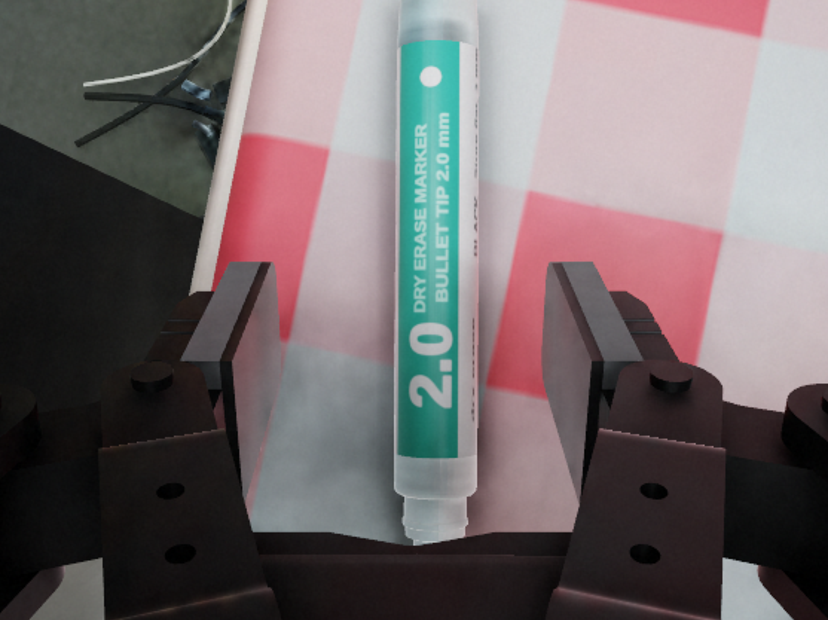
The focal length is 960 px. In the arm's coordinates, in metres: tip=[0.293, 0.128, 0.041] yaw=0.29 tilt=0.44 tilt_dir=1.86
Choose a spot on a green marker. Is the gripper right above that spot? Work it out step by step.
Green marker: at (419, 362)
Going straight down, the gripper lands at: (410, 325)
Gap right in the picture ~ 0.002 m
Gap up in the picture ~ -0.007 m
Picture right, in the arm's axes = (cos(yaw), sin(yaw)) = (cos(0.29), sin(0.29)) = (0.958, 0.286)
Picture up, in the arm's axes = (-sin(yaw), cos(yaw)) = (-0.286, 0.958)
Move = gap right * picture right + gap up * picture up = 0.002 * (0.958, 0.286) + (-0.007) * (-0.286, 0.958) = (0.004, -0.006) m
New position = tip + move = (0.293, 0.128) + (0.004, -0.006) = (0.297, 0.122) m
Length of the move = sqrt(0.004**2 + (-0.006)**2) = 0.007 m
Lined up (within 0.02 m)? 0.007 < 0.02, so yes
